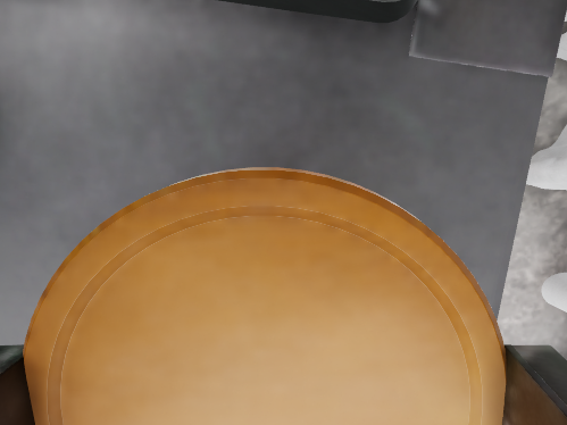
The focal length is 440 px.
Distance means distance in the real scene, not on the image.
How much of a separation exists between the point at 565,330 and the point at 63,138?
1110 millimetres

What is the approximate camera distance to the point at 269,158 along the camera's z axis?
138 millimetres

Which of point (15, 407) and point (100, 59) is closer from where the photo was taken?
point (15, 407)

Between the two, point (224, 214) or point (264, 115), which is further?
point (264, 115)

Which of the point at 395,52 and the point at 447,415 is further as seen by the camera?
the point at 395,52

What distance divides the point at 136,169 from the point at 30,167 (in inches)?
1.33

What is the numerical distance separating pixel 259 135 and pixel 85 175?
56 mm

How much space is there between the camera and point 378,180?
13.6 cm

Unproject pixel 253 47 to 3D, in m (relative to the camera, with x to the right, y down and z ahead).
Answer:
(-0.009, -0.050, 0.136)

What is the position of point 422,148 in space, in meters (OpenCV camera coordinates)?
(0.043, -0.020, 0.134)

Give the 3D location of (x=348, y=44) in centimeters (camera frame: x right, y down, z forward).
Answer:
(2.0, -5.0, 13.4)

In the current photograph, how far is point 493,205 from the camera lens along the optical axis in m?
0.13

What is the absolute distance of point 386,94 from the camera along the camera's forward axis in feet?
0.44

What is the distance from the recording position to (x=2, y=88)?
0.472ft

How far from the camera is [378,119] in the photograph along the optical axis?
13.4 centimetres

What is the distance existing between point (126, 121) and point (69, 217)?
3.6 centimetres

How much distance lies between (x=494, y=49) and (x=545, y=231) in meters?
0.96

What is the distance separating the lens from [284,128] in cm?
13.7

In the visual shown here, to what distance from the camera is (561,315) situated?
945mm

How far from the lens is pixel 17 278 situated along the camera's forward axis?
0.487 ft
